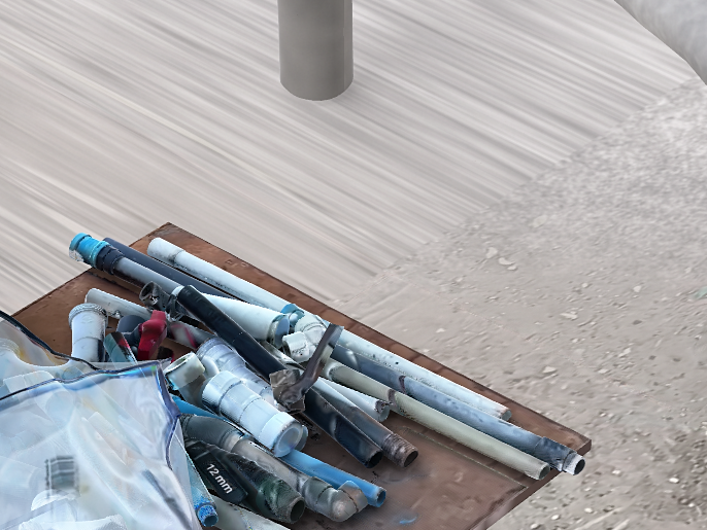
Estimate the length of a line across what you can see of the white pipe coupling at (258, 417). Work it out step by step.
True size ~ 10.6 cm
Endpoints: (208, 382), (296, 444)
Size in pixels = sqrt((296 - 208)**2 + (444 - 382)**2) = 108 px
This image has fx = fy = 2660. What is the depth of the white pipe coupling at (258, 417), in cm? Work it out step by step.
Distance from the camera = focal length * true size / size in pixels = 2660 * 10.6 / 108 = 261.1 cm
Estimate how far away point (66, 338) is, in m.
2.735
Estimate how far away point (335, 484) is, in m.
2.517
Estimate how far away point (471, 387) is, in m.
2.652
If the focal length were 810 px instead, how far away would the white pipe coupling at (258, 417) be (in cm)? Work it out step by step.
Distance from the camera = focal length * true size / size in pixels = 810 * 10.6 / 108 = 79.5 cm
